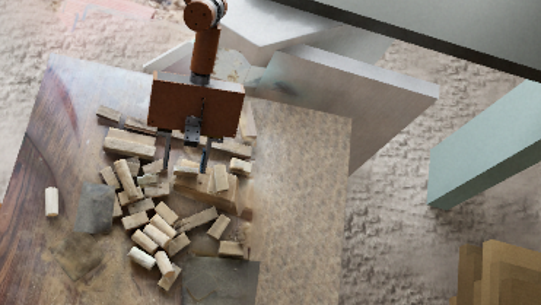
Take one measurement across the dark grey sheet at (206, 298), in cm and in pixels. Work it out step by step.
True size ≈ 13.9 cm
Endpoints: (181, 296), (255, 303)
Size in pixels = √((255 − 181)² + (303 − 296)²) = 74 px
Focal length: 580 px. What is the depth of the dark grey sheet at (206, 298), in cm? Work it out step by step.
Depth = focal length × true size / size in pixels = 580 × 13.9 / 74 = 108.9 cm
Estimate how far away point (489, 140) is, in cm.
175.9
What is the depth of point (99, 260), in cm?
104.4
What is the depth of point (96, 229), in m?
1.057
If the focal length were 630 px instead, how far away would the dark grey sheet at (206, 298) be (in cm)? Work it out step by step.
Depth = focal length × true size / size in pixels = 630 × 13.9 / 74 = 118.3 cm
